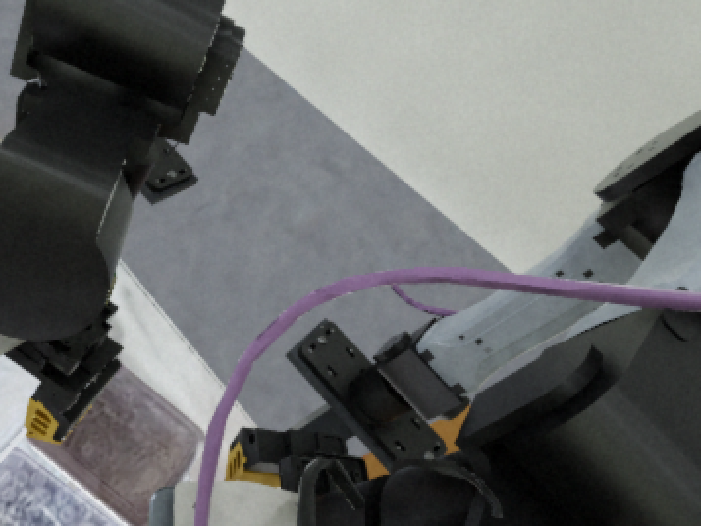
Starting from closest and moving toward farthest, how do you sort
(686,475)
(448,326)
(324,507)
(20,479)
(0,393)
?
(686,475), (324,507), (0,393), (20,479), (448,326)

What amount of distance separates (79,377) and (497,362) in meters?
0.345

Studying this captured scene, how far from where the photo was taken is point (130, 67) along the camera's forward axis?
0.203 m

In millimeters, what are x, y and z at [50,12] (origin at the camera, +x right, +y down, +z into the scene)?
(-114, -95, 183)

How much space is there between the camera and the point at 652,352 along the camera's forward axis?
0.628 ft

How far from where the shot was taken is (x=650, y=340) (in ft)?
0.635

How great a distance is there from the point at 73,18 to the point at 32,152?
72mm

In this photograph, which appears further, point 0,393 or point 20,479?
point 20,479

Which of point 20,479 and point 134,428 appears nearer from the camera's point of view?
point 20,479

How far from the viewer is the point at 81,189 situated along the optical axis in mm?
153

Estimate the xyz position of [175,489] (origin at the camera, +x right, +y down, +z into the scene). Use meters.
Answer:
(-0.084, 0.108, 0.246)

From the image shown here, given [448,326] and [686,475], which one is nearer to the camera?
[686,475]

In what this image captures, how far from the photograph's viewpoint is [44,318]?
0.173m

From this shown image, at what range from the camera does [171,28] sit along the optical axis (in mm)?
197

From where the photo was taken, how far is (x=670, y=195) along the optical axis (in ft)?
1.232

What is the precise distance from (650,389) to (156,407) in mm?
358

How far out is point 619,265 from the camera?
0.410 meters

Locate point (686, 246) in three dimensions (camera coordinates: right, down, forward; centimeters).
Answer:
(13.8, -0.8, 26.2)

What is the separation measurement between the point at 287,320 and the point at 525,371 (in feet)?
0.304

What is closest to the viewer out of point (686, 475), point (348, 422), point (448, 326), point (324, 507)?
point (686, 475)

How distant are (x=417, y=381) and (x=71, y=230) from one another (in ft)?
1.376

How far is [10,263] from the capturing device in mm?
159

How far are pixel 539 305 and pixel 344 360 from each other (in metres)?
0.267
